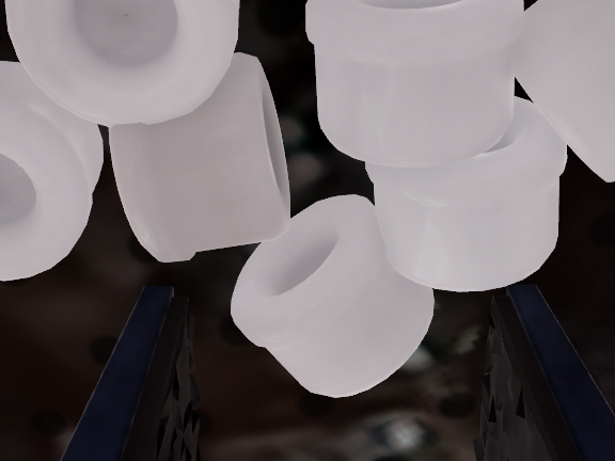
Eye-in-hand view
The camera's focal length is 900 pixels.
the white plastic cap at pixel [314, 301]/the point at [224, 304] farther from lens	point at [224, 304]
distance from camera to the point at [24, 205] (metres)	0.109
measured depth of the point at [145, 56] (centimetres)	9.8
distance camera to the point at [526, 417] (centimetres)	9.3
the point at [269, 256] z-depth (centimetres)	12.2
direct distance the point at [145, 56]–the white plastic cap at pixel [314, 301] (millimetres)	34
